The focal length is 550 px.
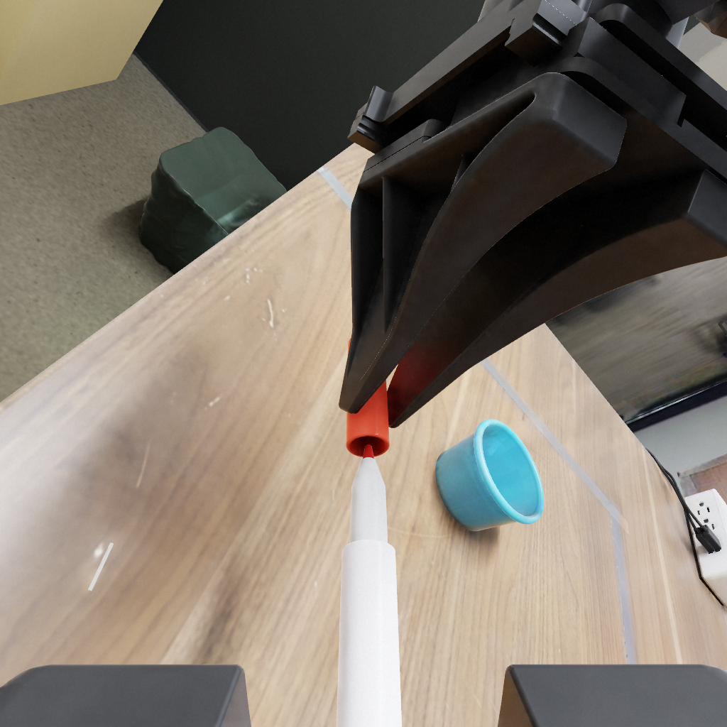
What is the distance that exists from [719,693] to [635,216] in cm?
11.4

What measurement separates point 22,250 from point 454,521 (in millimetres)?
1230

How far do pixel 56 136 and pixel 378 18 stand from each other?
3.104 ft

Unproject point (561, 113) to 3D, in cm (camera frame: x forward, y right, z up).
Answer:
(10.4, 3.7, 4.7)

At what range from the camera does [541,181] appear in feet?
0.396

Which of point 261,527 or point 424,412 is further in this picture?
point 424,412

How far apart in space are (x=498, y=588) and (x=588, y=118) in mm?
340

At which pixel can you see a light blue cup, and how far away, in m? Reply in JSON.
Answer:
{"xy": [482, 473], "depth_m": 0.351}

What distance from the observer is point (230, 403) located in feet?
0.942

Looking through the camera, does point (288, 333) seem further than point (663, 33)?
Yes

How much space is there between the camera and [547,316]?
16.3 cm

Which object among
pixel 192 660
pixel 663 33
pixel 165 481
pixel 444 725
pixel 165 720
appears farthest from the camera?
pixel 444 725

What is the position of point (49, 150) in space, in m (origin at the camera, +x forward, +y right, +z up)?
(1.409, -0.800, 0.541)

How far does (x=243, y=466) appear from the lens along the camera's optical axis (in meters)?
0.274

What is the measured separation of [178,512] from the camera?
238 mm

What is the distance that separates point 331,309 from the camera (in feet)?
1.292

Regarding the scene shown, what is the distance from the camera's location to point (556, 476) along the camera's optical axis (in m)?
0.531

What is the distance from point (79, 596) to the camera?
0.197m
